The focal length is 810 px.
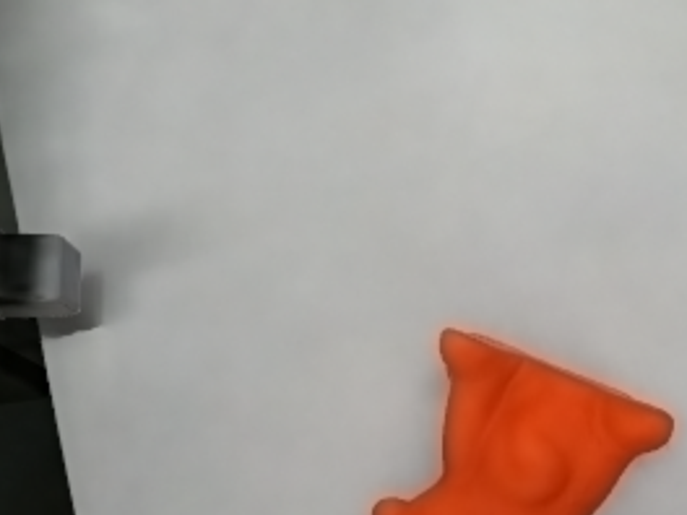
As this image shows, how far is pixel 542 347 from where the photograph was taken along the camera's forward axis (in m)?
0.26

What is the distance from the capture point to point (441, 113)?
11.35 inches

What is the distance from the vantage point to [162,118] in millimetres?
300

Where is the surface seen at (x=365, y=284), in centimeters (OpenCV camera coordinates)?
(0.9, 0.8, 26.9)

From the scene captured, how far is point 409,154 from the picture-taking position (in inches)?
11.17

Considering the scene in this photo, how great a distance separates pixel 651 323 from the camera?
25.2 centimetres

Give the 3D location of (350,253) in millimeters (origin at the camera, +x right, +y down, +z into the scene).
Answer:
(4, -2, 274)

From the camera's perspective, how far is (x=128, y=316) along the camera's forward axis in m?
0.28

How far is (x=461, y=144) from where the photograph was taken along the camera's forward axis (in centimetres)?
28.3

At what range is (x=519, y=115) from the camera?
284 mm

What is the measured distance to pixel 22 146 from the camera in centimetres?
30.2

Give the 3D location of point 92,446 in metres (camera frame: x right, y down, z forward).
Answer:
(-0.071, 0.055, 0.262)
